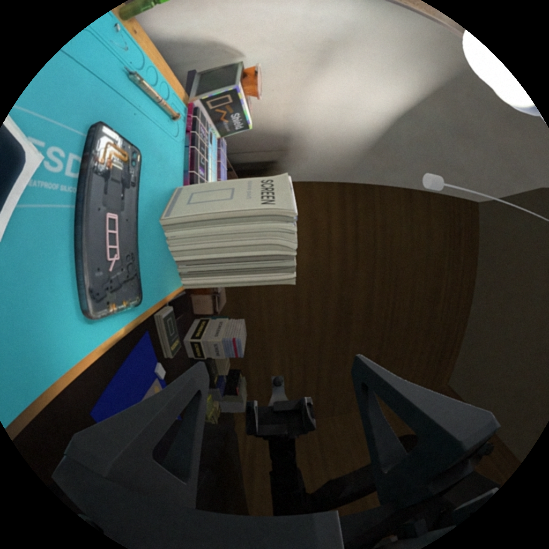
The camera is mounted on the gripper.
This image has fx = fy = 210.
**Question:** For this image, determine the depth of the magenta packet at pixel (187, 162). I need it in cm.
**Answer:** 28.8 cm.

**Question:** Please compare the blue flat sheet at pixel (131, 373) and the off-white packet at pixel (247, 199) and say which is nearer to the camera.
**Answer:** The off-white packet.

**Question:** What is the distance between the camera and the black shiny-edged box at pixel (223, 97) (cm)?
**Answer:** 28.9 cm.

**Question:** What distance separates the dark grey phone at pixel (102, 180) from the camera (cm)?
**Answer:** 11.3 cm.

**Question:** Of point (142, 101) and point (223, 182), which is a longer way from the camera?
**Answer:** Point (223, 182).

**Question:** does point (121, 313) exceed 40 cm in distance from the camera
Write 1 for yes and 0 for no.
**Answer:** 0

**Question:** Which is at a greater distance from the camera, point (197, 447) or point (241, 73)?
**Answer:** Point (241, 73).

**Question:** How far away from the viewer does point (219, 257) sit (cm)?
**Answer:** 27.3 cm.

